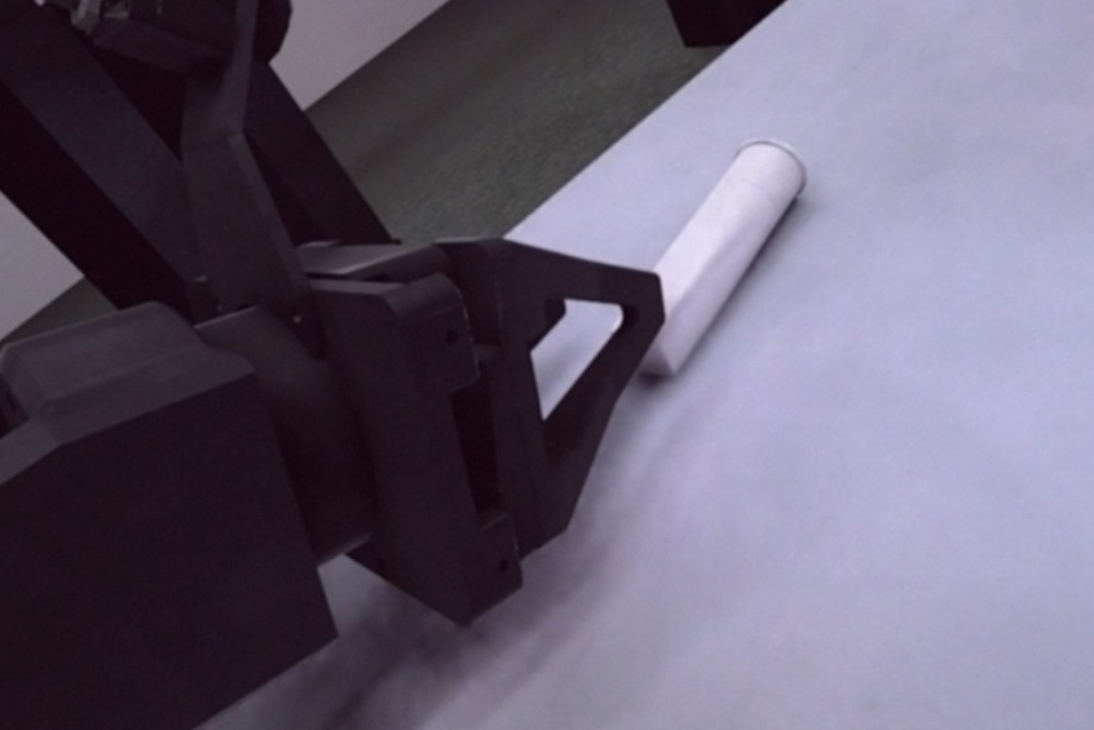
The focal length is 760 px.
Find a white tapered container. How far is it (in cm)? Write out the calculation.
Position in the image: (770, 188)
Opposite edges: (679, 234), (740, 277)
Size in the image = sqrt((740 - 679)^2 + (277 - 234)^2) = 75 px
Physical size: about 2.4 cm
Distance from the camera = focal length * physical size / size in the image = 760 * 2.4 / 75 = 24.3 cm
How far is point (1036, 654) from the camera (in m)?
0.131
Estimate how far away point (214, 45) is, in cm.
13.6
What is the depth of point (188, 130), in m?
0.154
